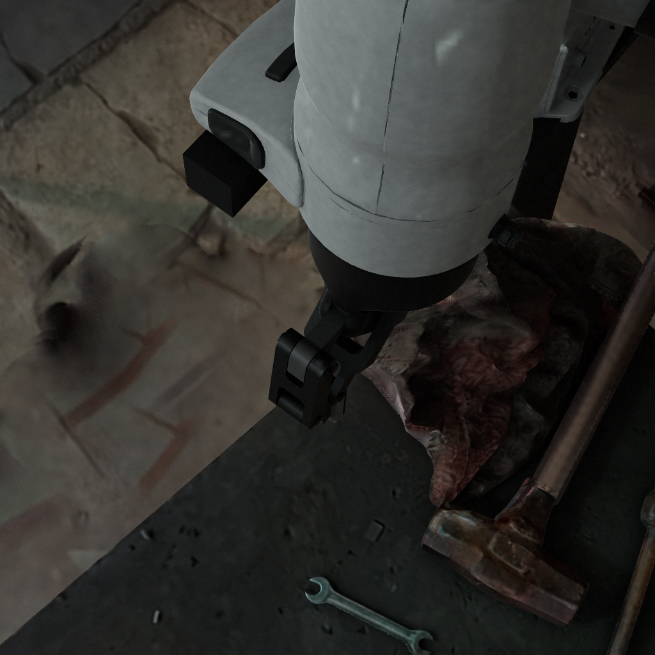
What's the camera's distance to the spanner near (361, 613) in m? Roughly is fine. Reply in plain English.
Answer: Roughly 0.93m.
Estimate the camera's range to the hammer near (496, 545). Give it in m. Roughly is fine. Reply in plain English.
Answer: It's about 0.91m away.
What's the camera depth reading for the point at (440, 54) in m? Roughly is fine. Reply in plain English.
Answer: Maybe 0.37m.
Tell me if the long screwdriver near (639, 573) is nearer to the camera than 2m.
Answer: yep
Does the camera see the point at (54, 643) at a greater distance than the point at (3, 452)?
Answer: nope
